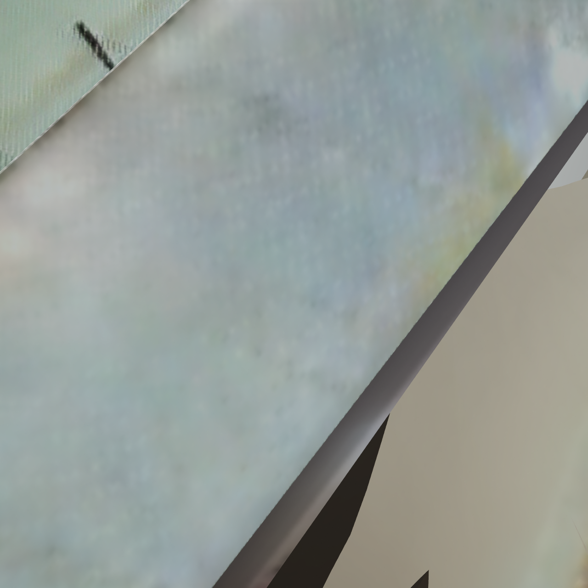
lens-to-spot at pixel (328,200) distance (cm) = 27.4
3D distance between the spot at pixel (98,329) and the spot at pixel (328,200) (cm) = 6.0
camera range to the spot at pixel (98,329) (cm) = 23.9
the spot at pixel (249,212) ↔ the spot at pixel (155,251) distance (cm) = 2.3
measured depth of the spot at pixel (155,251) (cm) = 24.6
